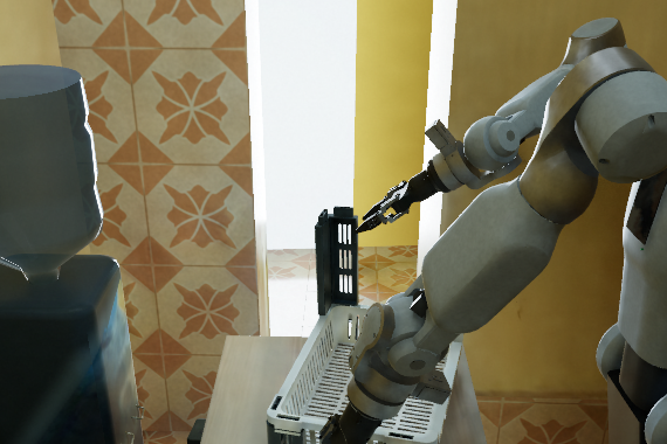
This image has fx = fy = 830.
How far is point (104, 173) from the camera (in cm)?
230.4
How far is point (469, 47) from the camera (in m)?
1.915
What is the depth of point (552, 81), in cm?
151.4
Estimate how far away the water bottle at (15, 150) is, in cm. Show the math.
Real span ≈ 40.9 cm
Edges: (2, 65), (36, 284)
Span in pixels = √((36 − 2)² + (284 − 65)²) = 222 px
Distance = focal length × real span / span in pixels = 830 × 40.9 / 222 = 152.9 cm
